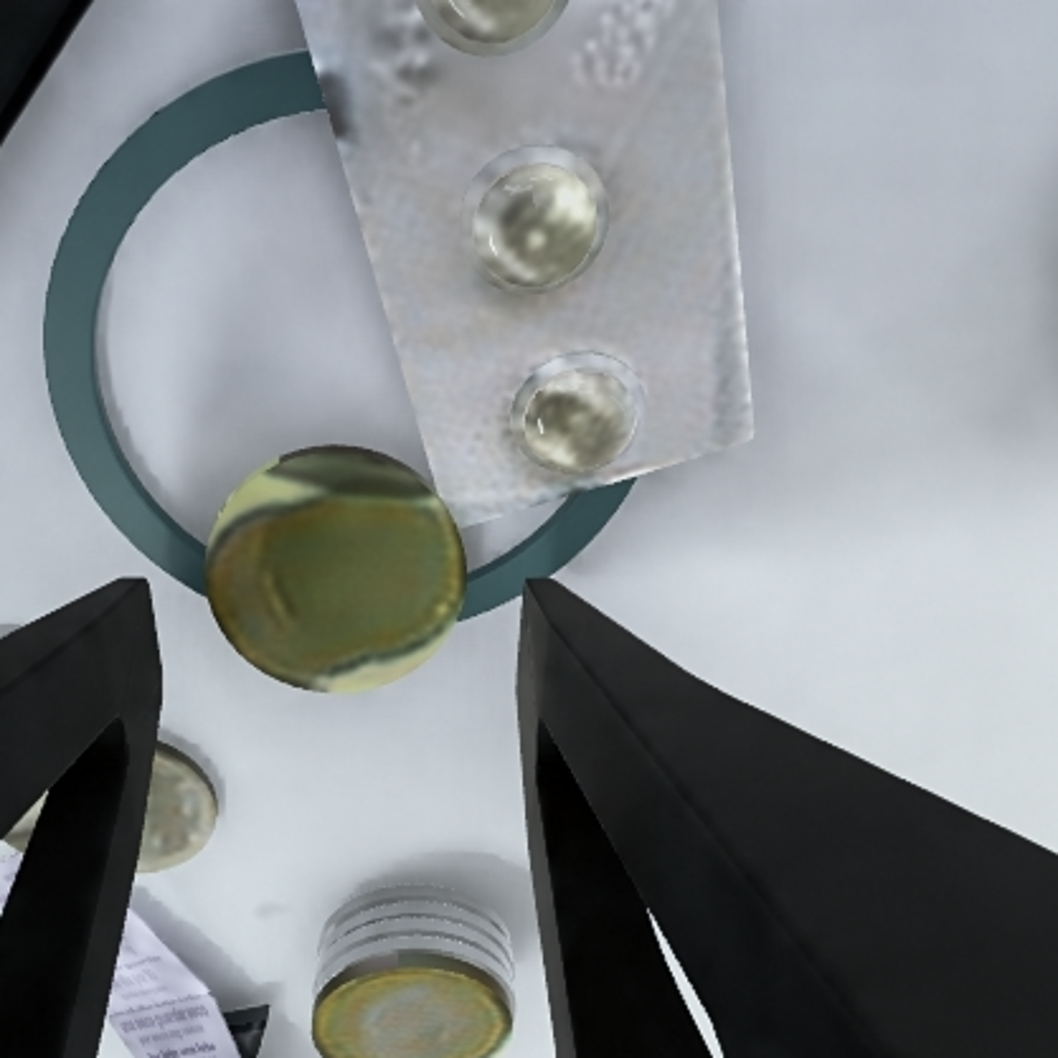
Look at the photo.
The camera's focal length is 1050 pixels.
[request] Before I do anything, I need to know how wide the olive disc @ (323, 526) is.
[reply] 2.7 centimeters
